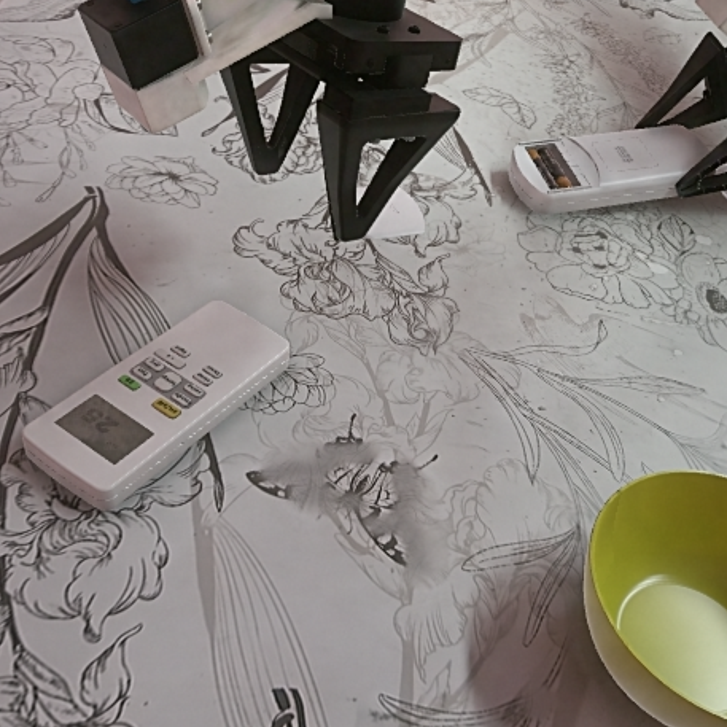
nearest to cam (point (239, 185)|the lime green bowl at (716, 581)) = the lime green bowl at (716, 581)
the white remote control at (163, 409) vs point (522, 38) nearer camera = the white remote control at (163, 409)
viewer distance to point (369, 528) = 0.38 metres
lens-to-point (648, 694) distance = 0.30 metres
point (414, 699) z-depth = 0.33 metres
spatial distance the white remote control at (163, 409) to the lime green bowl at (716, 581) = 0.25 metres
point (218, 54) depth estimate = 0.36 metres
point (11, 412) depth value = 0.40 metres
